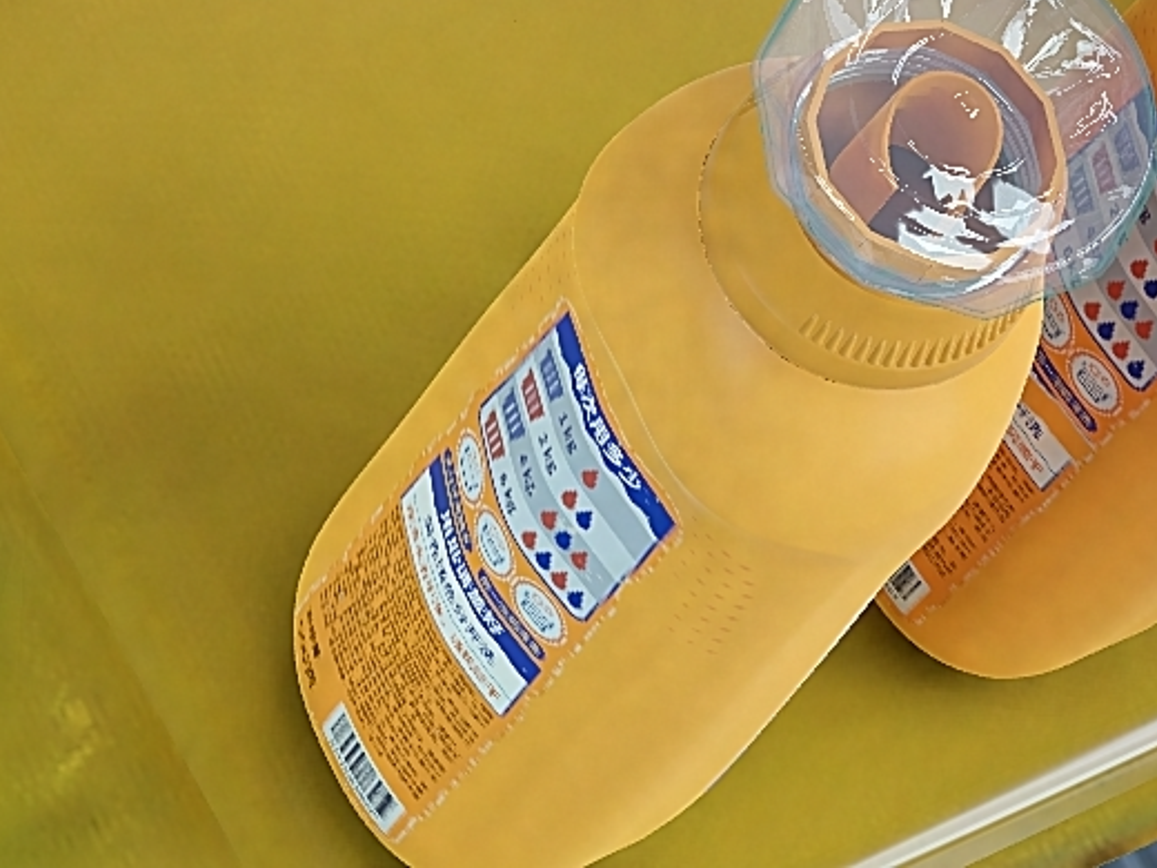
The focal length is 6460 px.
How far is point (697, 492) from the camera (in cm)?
105.4
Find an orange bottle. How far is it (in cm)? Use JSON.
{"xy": [697, 361], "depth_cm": 103.6}
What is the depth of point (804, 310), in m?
1.018
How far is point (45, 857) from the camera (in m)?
1.229
